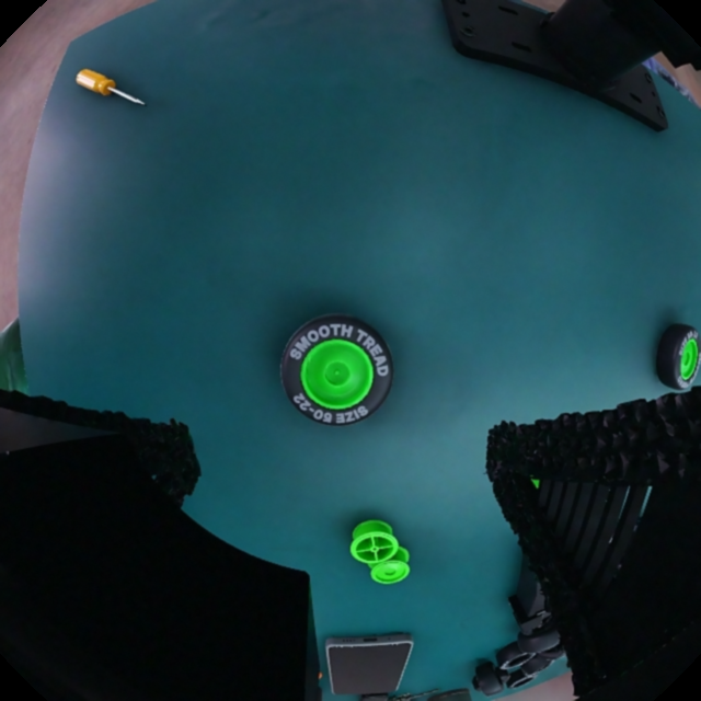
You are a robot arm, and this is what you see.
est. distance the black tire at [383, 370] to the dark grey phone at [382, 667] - 31.7 centimeters
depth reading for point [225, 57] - 12.2 centimeters
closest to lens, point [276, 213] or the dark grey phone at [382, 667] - point [276, 213]
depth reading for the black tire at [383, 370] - 13.5 centimeters
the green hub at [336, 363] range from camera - 14.0 centimeters
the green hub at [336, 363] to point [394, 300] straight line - 4.2 centimeters
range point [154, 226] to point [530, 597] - 36.3 centimeters
